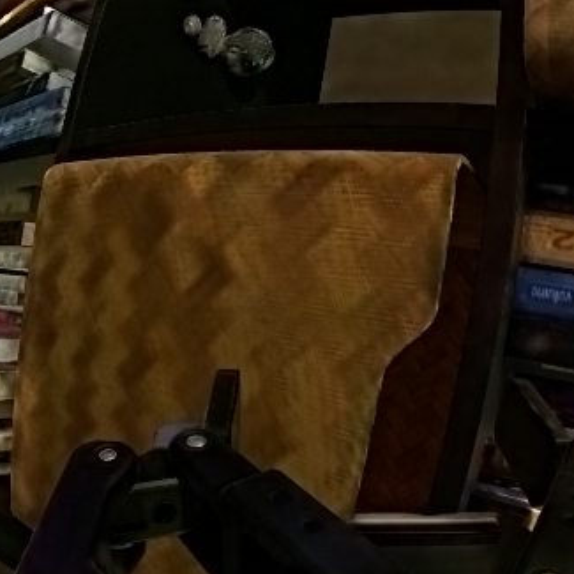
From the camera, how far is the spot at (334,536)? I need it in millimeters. 77 millimeters
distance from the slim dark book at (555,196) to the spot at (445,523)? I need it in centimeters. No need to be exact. 22 centimeters
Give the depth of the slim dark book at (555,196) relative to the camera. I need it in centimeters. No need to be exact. 26 centimeters
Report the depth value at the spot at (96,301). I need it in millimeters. 357 millimeters
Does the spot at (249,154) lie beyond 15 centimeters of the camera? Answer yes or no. Yes
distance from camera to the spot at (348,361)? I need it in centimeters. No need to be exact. 26 centimeters
